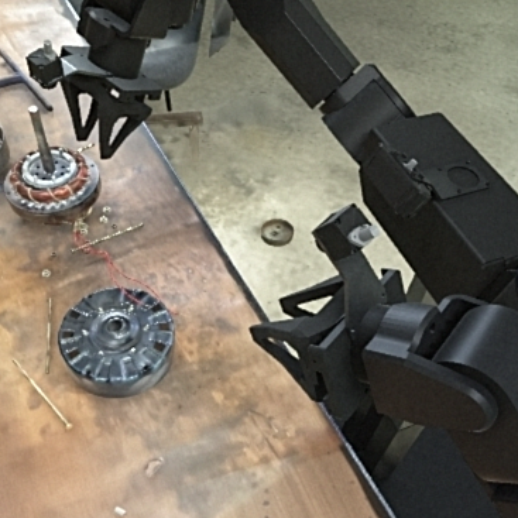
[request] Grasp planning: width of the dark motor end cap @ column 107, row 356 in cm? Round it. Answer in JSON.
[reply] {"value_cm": 14}
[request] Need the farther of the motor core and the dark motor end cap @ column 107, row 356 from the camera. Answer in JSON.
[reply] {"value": "motor core"}
